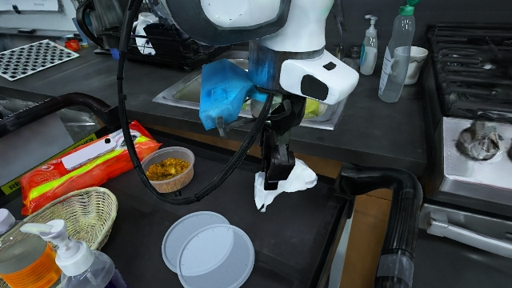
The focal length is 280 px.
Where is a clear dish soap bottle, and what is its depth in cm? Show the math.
Pixel: (395, 77)
Edges: (386, 48), (410, 52)
Apparent size = √((410 − 386)² + (52 − 48)²) = 24 px
Physical size ≈ 5.5 cm
Distance = focal length × physical size ÷ apparent size = 280 × 5.5 ÷ 24 = 64.2 cm
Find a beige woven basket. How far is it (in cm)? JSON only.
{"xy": [90, 216], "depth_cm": 51.1}
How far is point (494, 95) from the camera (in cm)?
52.4
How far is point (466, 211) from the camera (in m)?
0.51
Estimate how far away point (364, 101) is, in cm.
74.5
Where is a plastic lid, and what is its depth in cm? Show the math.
Pixel: (221, 262)
Edges: (177, 256), (254, 256)
Apparent size = 254 − 177 = 77 px
Physical size ≈ 11.8 cm
Distance = focal length × physical size ÷ apparent size = 280 × 11.8 ÷ 77 = 42.9 cm
